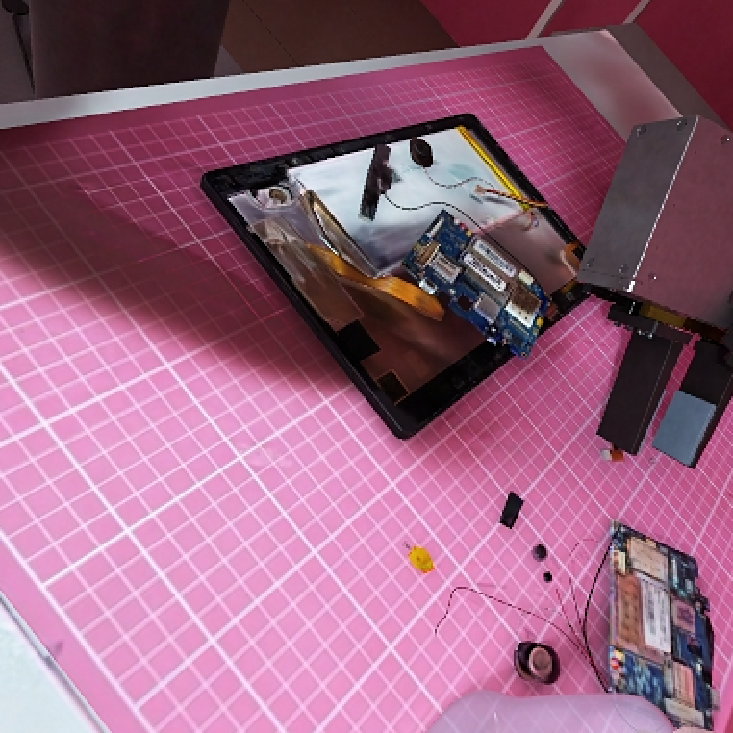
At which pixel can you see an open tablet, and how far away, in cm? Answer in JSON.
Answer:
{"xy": [374, 328], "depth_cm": 29.8}

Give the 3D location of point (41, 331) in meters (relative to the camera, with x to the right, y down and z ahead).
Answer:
(-0.127, -0.013, 0.235)

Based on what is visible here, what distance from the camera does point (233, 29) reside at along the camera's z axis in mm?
1601

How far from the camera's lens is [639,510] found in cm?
32.2

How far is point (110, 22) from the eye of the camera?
47.7 cm

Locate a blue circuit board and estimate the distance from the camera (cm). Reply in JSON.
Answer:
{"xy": [641, 601], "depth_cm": 28.3}

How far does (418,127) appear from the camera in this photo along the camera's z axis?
1.310 ft

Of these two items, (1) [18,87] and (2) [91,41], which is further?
(1) [18,87]

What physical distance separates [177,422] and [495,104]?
38.9cm

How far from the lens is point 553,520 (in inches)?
11.51

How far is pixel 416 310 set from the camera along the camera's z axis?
1.009 feet

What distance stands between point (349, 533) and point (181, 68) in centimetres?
46.9

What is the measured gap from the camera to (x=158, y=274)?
26.8cm

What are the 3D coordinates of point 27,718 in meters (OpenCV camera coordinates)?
(-0.103, 0.108, 0.178)

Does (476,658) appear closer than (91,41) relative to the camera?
Yes

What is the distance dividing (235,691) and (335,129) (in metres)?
0.318

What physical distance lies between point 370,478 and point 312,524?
0.118 ft

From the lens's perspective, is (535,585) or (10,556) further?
(535,585)

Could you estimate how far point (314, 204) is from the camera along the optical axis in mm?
319
